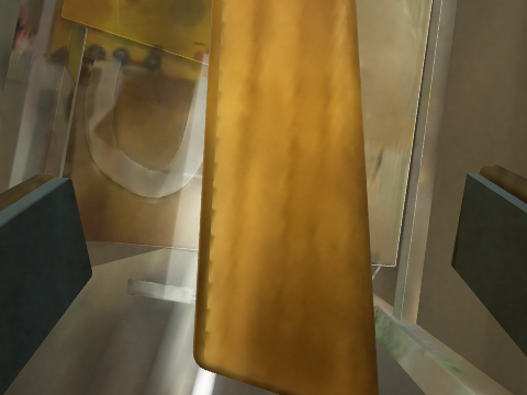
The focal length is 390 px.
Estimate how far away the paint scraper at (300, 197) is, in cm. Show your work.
Actual size ≈ 3.5 cm
Edge pixels: (200, 197), (367, 197)
Size in pixels = 367 - 200 = 167 px
Distance = focal length * actual size / size in pixels = 390 * 3.5 / 167 = 8.2 cm
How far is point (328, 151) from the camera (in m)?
0.08
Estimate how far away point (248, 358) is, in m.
0.08
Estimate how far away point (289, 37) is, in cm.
8.4
